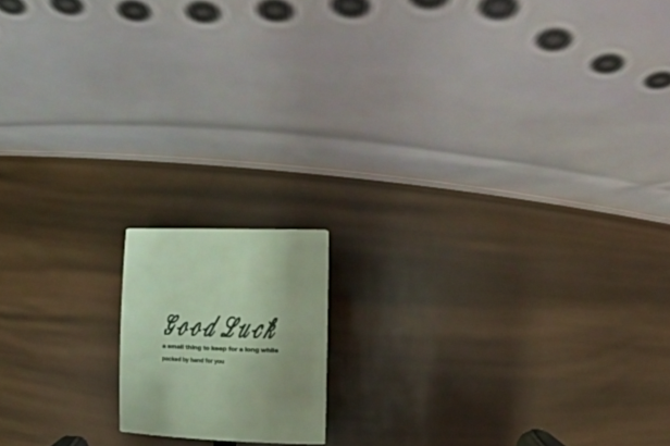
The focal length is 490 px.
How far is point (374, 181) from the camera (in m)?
0.218
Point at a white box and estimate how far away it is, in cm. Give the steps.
Location: (193, 367)
Edge pixels: (120, 339), (327, 342)
Size in pixels = sqrt((327 - 120)^2 + (342 - 339)^2) = 207 px
Physical size ≈ 7.7 cm
Distance = focal length * physical size / size in pixels = 490 * 7.7 / 207 = 18.2 cm
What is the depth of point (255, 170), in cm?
21.9
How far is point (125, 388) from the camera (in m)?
0.172
